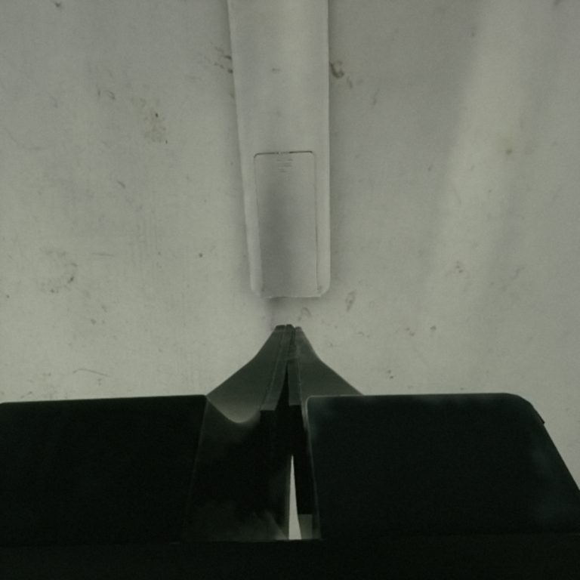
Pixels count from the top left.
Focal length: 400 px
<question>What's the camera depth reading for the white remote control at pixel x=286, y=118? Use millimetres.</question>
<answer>152 mm</answer>
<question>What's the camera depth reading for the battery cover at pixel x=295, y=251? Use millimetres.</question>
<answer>170 mm</answer>
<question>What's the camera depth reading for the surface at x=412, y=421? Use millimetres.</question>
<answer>34 mm</answer>
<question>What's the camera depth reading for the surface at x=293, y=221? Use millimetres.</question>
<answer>166 mm</answer>
